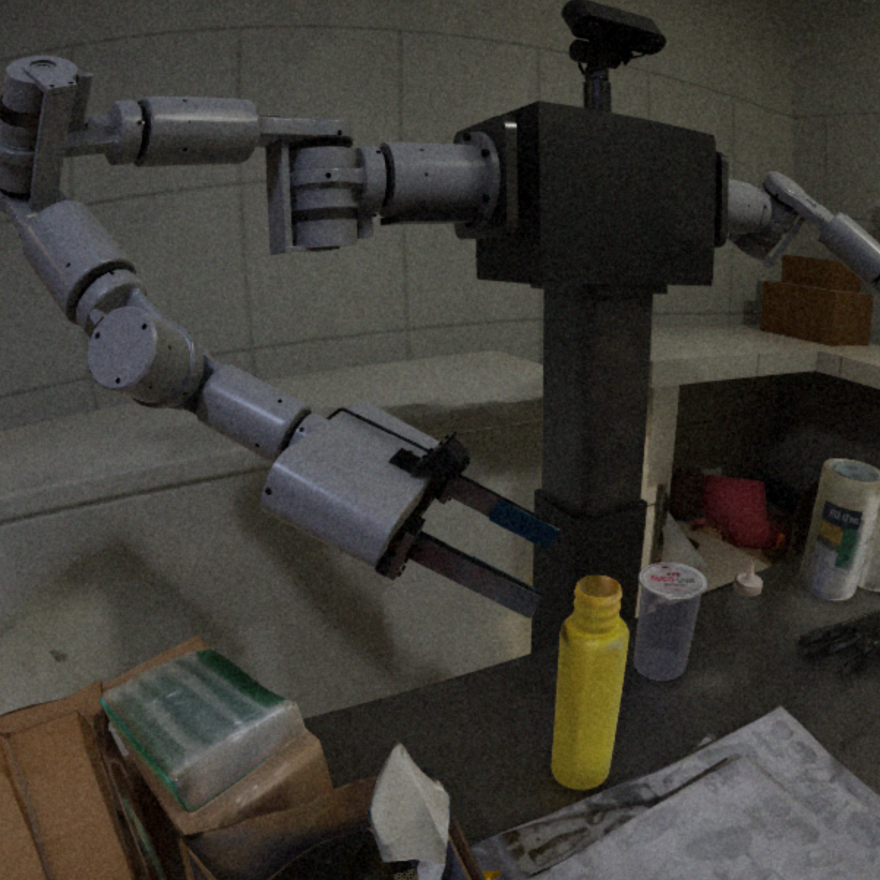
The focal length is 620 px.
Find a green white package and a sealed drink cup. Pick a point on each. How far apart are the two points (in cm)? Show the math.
Green white package: pixel (157, 713), depth ≈ 40.3 cm
Sealed drink cup: pixel (659, 592), depth ≈ 61.1 cm
Difference across the image ≈ 43.1 cm
Depth difference = 61.1 - 40.3 = 20.8 cm
Total distance = sqrt(difference across the image^2 + depth difference^2) = sqrt(43.1^2 + 20.8^2) = 47.9 cm
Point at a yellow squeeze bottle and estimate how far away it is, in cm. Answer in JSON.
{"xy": [583, 674], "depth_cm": 45.6}
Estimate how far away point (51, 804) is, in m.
0.34
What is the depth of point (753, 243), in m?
0.97
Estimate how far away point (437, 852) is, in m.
0.33
